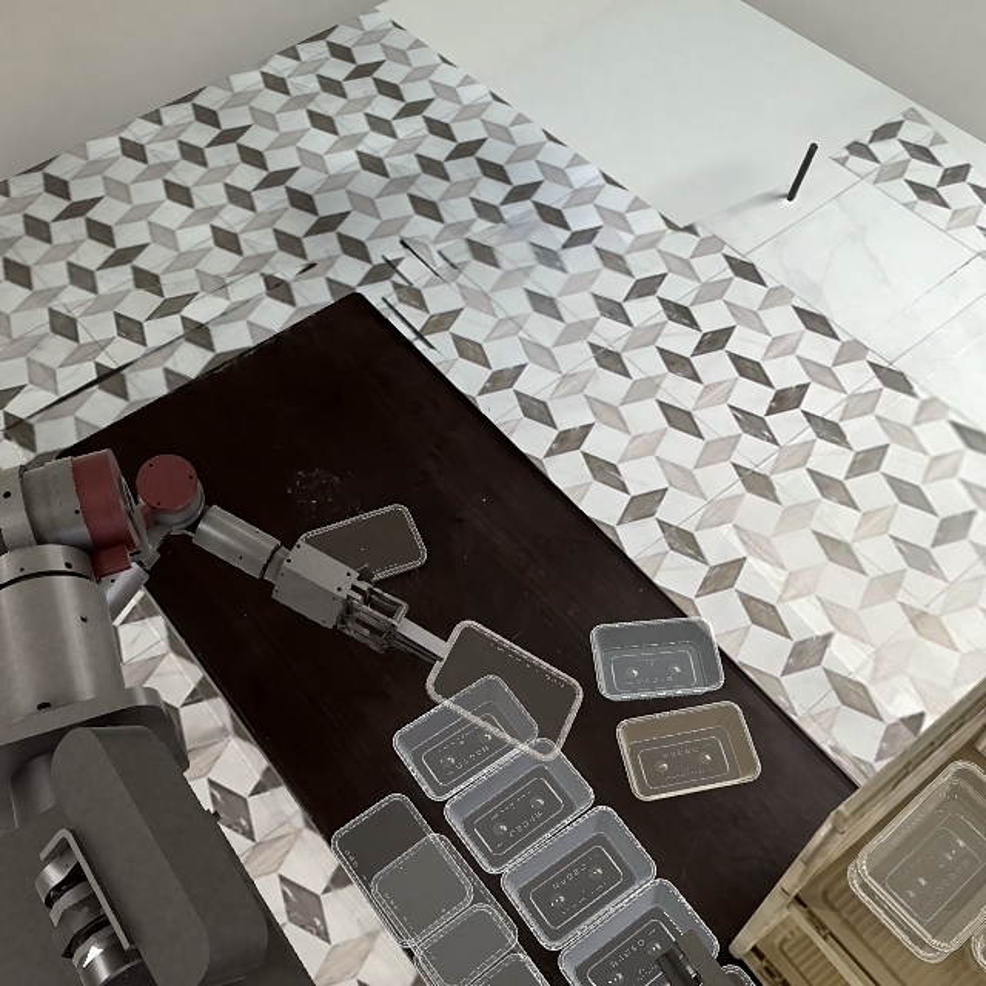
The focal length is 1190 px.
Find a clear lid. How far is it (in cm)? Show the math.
Pixel: (501, 707)
Opposite edges: (445, 656), (569, 728)
Span in pixels = √((569 - 445)² + (728 - 656)²) = 143 px
Physical span ≈ 16.8 cm
Depth = focal length · physical span / span in pixels = 1190 · 16.8 / 143 = 139.8 cm
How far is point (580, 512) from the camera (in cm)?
182.5
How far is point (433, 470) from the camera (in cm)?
187.1
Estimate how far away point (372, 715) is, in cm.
162.7
